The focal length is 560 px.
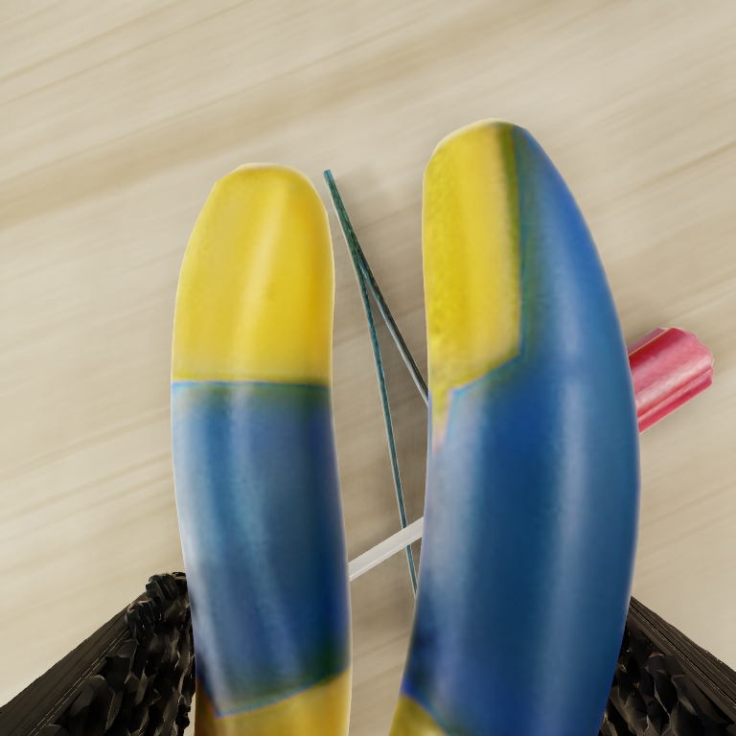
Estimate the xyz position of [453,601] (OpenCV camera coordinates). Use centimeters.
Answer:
(1.0, 2.8, 6.6)

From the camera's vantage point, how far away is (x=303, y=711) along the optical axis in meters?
0.072

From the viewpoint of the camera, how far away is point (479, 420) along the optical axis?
68 millimetres

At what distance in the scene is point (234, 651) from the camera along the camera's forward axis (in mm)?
75

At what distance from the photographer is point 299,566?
0.245ft

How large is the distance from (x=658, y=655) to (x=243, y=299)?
0.228 ft

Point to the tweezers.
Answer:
(356, 258)

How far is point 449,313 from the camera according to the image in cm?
7.3

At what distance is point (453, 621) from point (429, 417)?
25 millimetres

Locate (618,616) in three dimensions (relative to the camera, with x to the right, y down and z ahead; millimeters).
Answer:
(28, 28, 63)

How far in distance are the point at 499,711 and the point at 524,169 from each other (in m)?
0.066

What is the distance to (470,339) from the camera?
2.78 inches

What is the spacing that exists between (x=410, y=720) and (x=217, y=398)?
4.9 cm

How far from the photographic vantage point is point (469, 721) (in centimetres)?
6.4

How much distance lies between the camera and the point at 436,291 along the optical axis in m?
0.075

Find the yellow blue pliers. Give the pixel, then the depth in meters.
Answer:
(540, 619), 0.063 meters
